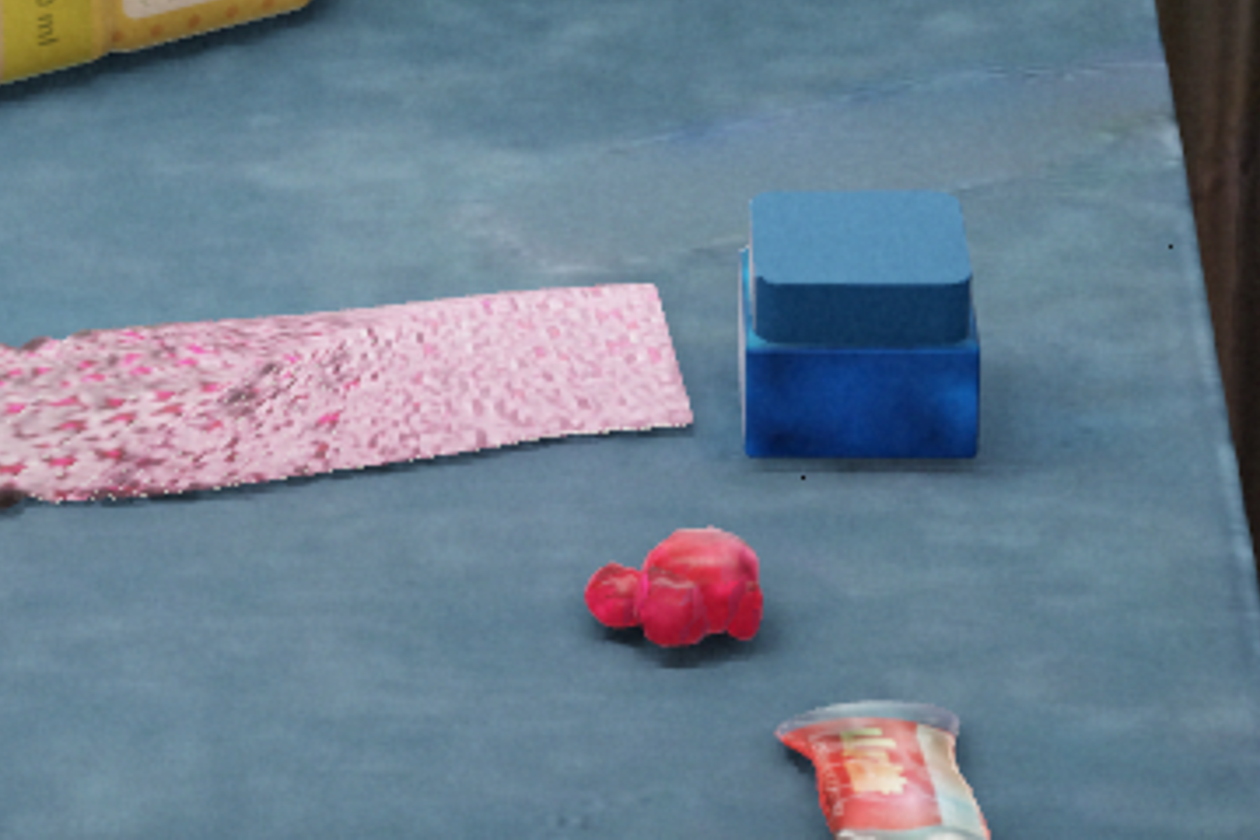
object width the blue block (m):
0.06
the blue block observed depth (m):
1.28
